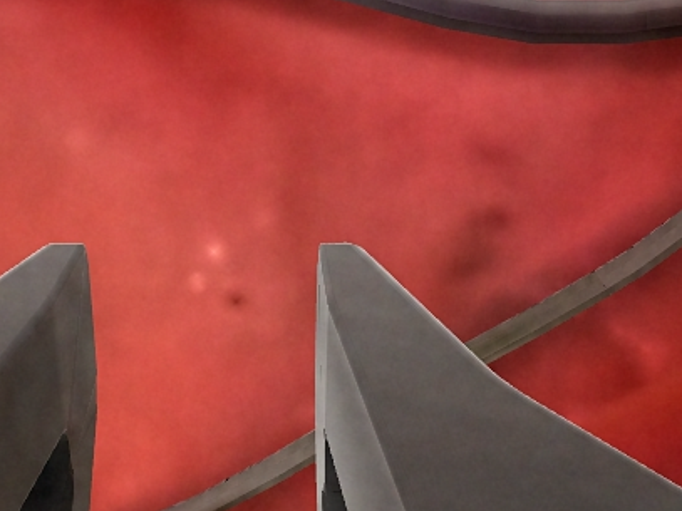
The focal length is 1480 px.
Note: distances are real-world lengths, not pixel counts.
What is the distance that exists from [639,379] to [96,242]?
68 millimetres

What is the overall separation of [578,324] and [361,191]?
0.032 meters

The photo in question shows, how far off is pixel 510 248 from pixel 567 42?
0.027 metres

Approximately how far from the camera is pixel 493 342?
0.177 metres

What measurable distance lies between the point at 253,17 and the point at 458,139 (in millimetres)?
27

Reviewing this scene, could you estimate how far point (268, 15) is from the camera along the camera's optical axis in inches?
6.42

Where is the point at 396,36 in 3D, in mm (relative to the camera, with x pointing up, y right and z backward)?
(24, 6, -165)

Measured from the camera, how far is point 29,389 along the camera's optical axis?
0.270ft

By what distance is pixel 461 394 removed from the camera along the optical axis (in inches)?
2.82

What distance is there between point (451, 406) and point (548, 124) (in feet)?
0.341

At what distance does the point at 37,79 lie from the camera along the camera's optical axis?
0.542 feet

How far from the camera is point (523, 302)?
180 millimetres

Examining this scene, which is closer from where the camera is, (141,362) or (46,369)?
(46,369)

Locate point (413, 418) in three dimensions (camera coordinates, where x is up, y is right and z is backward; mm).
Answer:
(-7, 3, -68)

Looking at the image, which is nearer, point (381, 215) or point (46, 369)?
point (46, 369)

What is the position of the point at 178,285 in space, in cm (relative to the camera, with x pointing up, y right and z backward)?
(-0.4, -1.9, -17.7)

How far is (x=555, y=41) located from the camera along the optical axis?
162 millimetres

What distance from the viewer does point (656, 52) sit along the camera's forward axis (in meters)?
0.167

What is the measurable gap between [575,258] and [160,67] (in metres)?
0.054

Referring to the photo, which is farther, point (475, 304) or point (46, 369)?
point (475, 304)

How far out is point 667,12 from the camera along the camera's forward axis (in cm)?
16.0
